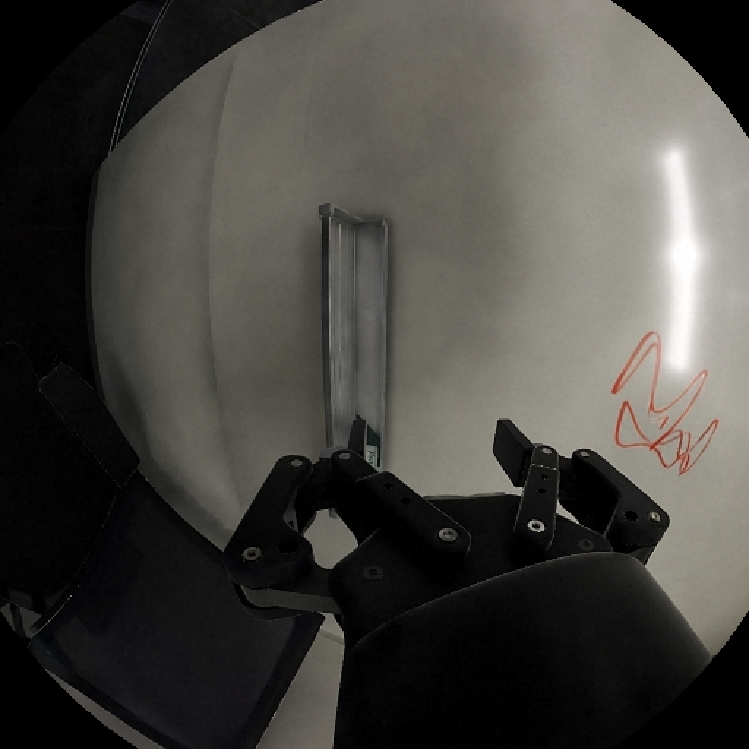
gripper move toward the red marker stroke at pixel [618, 443] (centimetres; count right and down and forward as positive)	[21.2, 5.3, 5.3]
the spot at [283, 218] distance along gripper axis (centimetres)	19.7
end-effector offset to the silver whiteboard tray at pixel [341, 230] (centimetres; use signs: + is right and down and forward)	[-6.4, -13.6, 12.9]
TCP to the spot at [443, 89] along tool axis (centimetres)	12.5
